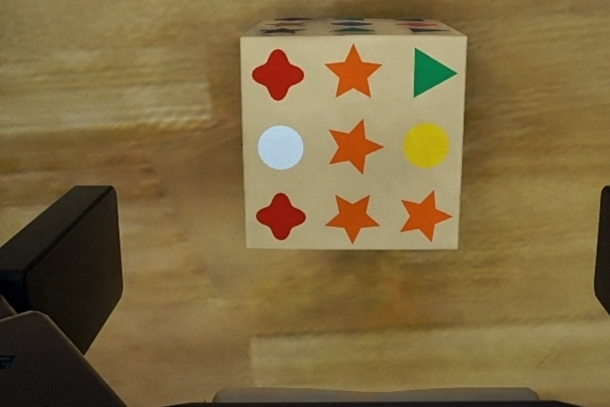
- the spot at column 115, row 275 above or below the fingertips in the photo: below
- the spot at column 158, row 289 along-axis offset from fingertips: 3.8 inches
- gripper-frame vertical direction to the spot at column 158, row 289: down
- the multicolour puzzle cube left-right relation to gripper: left
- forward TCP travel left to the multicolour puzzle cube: 1.6 inches
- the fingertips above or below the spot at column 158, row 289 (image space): above
